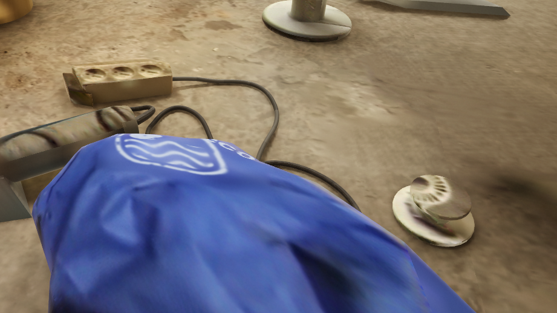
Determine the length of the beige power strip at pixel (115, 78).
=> about 6.7 inches
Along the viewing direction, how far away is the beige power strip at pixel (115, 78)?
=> about 30.3 inches
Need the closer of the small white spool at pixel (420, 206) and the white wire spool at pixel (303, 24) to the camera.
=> the small white spool
